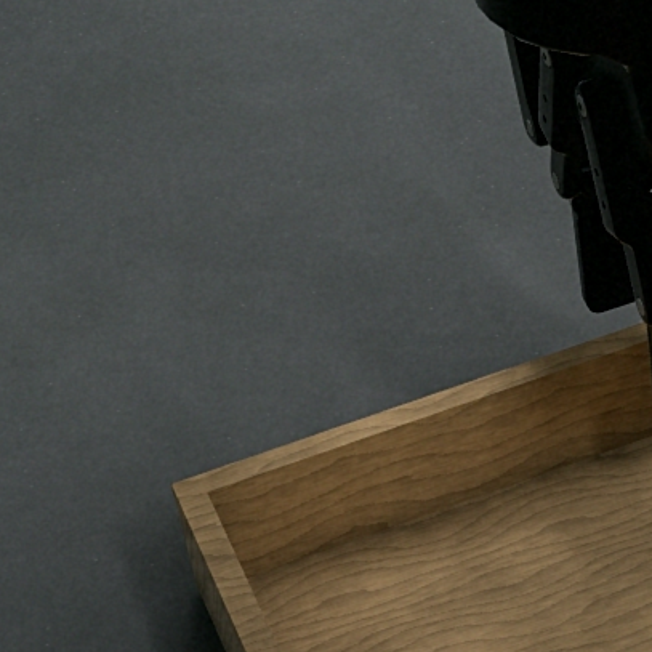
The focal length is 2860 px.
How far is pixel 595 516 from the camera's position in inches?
31.03

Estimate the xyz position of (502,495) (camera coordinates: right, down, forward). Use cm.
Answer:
(4.9, 4.7, 80.0)

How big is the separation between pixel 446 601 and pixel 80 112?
0.28 meters

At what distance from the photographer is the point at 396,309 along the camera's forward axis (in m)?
0.88

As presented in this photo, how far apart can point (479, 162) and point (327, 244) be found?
0.06 m

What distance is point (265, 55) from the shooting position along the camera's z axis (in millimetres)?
995

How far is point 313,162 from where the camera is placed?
94.2 centimetres

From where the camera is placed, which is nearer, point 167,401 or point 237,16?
point 167,401

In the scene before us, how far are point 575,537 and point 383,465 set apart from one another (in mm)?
56

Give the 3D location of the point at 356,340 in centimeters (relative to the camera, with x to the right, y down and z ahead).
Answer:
(0.9, 0.4, 86.9)

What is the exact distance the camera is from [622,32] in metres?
0.68

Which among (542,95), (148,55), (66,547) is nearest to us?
(542,95)

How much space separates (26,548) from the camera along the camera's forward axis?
82.1 cm

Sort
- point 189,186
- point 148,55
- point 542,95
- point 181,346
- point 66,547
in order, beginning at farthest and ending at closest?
1. point 148,55
2. point 189,186
3. point 181,346
4. point 66,547
5. point 542,95

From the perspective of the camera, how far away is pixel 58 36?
1.02 metres

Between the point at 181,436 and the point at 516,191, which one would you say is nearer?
the point at 181,436

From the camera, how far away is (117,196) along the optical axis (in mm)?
945

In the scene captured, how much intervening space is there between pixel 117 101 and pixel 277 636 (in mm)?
275

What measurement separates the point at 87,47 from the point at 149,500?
0.24m

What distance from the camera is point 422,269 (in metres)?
0.89

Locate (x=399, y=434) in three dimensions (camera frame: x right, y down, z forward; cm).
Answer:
(2.0, 3.0, 77.9)

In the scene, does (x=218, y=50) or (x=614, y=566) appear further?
(x=218, y=50)

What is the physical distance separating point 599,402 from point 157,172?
0.712ft
